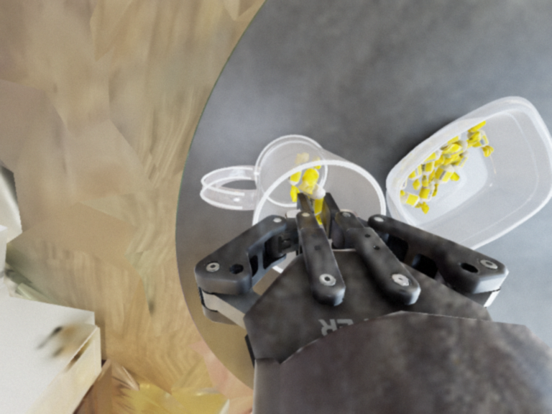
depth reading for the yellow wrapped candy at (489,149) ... 26 cm
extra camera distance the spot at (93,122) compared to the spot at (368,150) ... 65 cm
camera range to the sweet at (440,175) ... 27 cm
